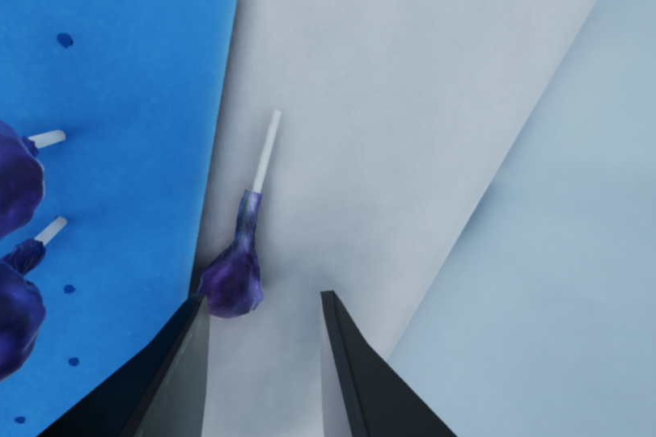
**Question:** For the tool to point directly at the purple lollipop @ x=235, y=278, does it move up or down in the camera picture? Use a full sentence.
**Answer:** Judging by the wrist camera, the tool tip reaches alignment with the purple lollipop @ x=235, y=278 by moving up.

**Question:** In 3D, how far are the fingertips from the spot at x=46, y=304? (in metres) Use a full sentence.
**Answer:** Right now, the spot at x=46, y=304 is 0.082 m from the gripper tips.

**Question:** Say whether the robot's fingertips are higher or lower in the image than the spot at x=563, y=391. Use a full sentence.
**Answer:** In the image, the robot's fingertips appear higher than the spot at x=563, y=391.

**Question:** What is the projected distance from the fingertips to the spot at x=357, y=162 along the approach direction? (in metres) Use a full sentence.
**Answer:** Counting only the direction the gripper points, the spot at x=357, y=162 is ahead of the jaw tips by 0.046 m.

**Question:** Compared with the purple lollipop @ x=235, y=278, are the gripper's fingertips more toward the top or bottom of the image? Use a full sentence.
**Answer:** The gripper's fingertips are nearer the bottom of the image than the purple lollipop @ x=235, y=278.

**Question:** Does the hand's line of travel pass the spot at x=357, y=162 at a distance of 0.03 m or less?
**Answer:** no

